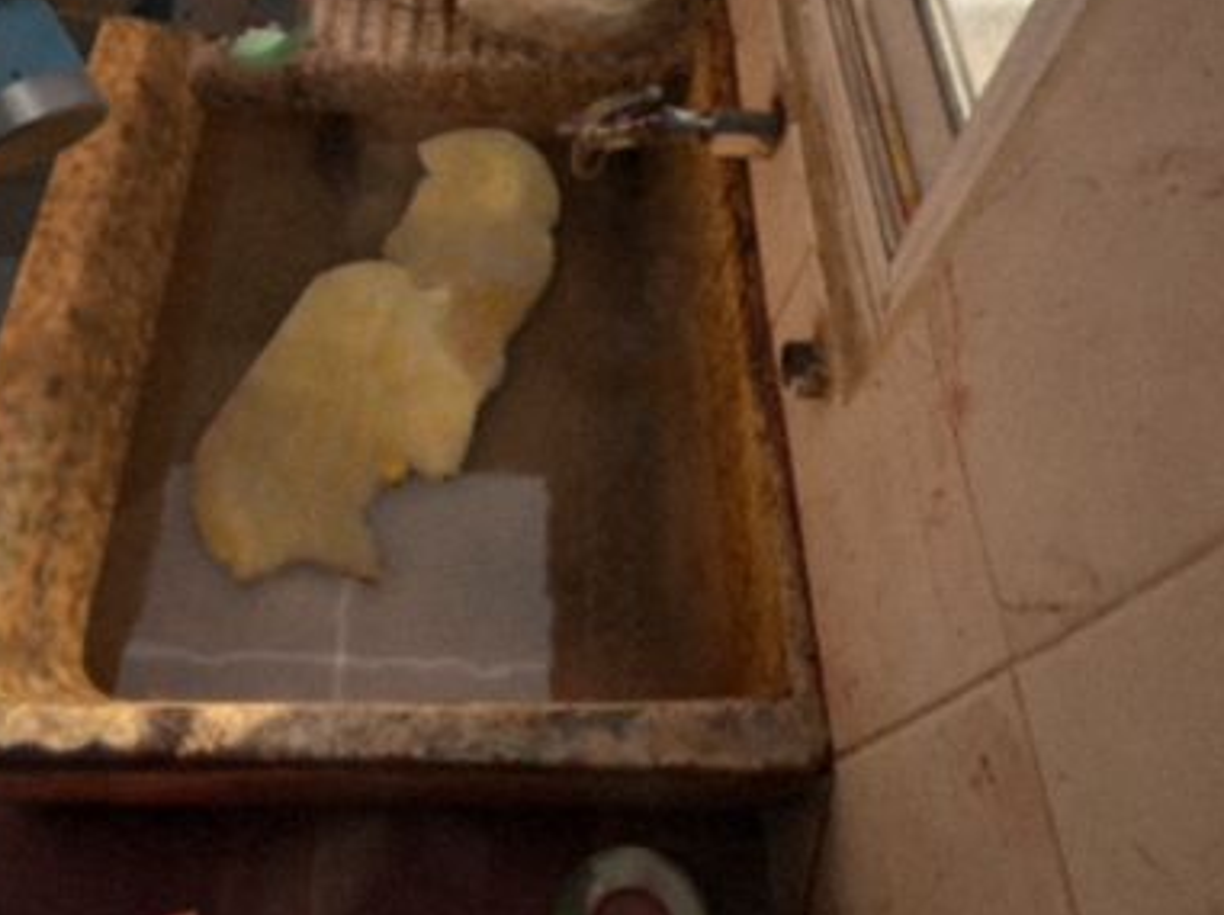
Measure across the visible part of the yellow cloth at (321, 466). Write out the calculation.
True span ≈ 26.1 cm
Endpoints: (239, 583), (443, 294)
Span in pixels = √((443 − 239)² + (583 − 294)²) = 354 px
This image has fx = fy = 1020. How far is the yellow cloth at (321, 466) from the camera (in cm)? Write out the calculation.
Depth = focal length × true span ÷ span in pixels = 1020 × 26.1 ÷ 354 = 75.2 cm
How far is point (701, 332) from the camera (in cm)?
79.1
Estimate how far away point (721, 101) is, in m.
0.790
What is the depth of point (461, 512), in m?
0.718
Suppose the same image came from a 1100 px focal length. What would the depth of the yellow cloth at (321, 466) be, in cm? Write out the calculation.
Depth = focal length × true span ÷ span in pixels = 1100 × 26.1 ÷ 354 = 81.1 cm
